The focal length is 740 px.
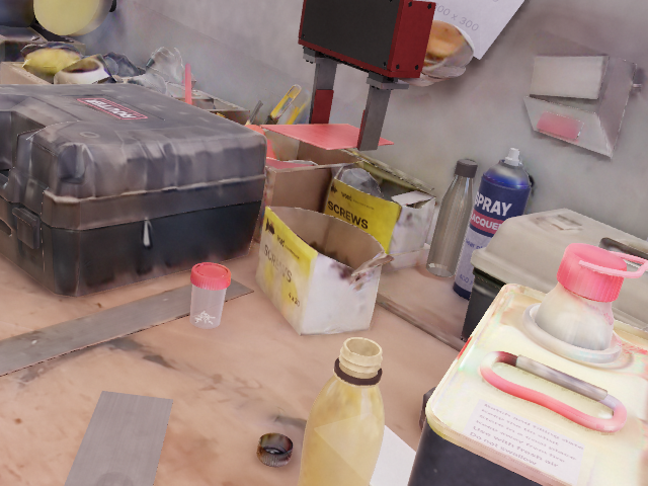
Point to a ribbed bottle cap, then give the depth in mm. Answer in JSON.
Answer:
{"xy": [274, 447], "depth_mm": 636}

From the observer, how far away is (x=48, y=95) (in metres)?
0.945

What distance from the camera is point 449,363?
0.836 meters

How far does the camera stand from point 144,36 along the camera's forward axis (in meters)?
1.628

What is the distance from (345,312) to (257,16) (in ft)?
2.345

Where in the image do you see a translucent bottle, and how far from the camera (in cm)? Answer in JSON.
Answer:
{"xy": [448, 250], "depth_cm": 105.0}

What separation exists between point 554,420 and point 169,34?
1.419 m

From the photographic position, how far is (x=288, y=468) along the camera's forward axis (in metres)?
0.619

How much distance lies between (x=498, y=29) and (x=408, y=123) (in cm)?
20.6

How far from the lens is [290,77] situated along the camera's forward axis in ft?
4.274

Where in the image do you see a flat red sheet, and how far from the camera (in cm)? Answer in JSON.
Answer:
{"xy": [336, 141], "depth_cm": 79.0}

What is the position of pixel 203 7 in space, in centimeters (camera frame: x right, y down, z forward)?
(-24.0, -46.6, 145.9)

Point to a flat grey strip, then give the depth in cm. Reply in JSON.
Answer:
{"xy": [129, 450], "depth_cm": 60.0}

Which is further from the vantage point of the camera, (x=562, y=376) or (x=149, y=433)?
(x=149, y=433)

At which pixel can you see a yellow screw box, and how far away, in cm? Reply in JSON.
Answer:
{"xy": [297, 259], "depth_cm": 83.8}

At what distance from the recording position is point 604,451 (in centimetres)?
28.7

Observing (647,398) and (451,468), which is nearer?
(451,468)

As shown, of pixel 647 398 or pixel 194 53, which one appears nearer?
pixel 647 398

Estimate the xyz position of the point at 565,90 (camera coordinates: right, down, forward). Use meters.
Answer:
(0.300, -0.189, 0.931)

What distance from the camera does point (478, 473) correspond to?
269mm

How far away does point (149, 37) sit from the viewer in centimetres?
161.3

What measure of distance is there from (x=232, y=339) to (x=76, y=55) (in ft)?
3.020
